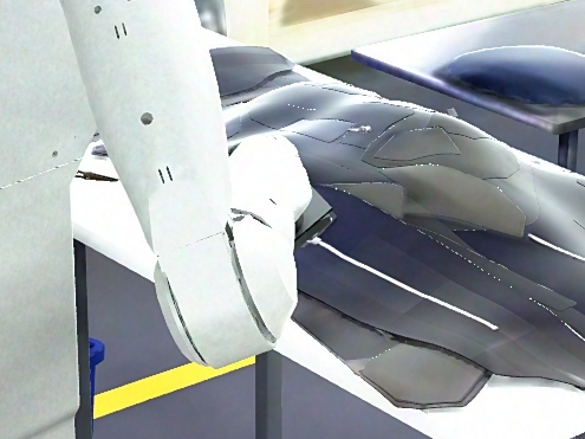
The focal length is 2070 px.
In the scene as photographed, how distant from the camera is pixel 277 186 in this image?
201.7cm

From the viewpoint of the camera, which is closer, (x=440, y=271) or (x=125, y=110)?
(x=125, y=110)

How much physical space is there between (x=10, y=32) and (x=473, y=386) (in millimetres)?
616

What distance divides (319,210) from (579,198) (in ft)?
1.528

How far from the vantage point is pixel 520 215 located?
248.0 centimetres

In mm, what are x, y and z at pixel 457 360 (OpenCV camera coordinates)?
(180, 153, 2250)

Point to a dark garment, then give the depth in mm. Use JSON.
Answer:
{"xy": [396, 295], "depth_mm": 2382}

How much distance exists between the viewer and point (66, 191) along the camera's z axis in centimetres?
216.9

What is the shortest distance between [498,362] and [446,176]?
1.124 feet

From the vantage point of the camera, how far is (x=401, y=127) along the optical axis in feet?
8.575

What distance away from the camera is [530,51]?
3978 mm

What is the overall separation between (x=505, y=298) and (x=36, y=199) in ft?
1.831

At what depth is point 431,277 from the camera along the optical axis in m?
2.395

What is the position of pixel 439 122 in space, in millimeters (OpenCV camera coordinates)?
(185, -122, 2608)

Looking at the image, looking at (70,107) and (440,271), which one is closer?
(70,107)

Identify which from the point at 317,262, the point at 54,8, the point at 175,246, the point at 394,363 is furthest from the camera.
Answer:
the point at 317,262

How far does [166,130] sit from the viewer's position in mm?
1737

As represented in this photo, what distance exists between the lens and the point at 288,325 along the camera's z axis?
7.759 feet
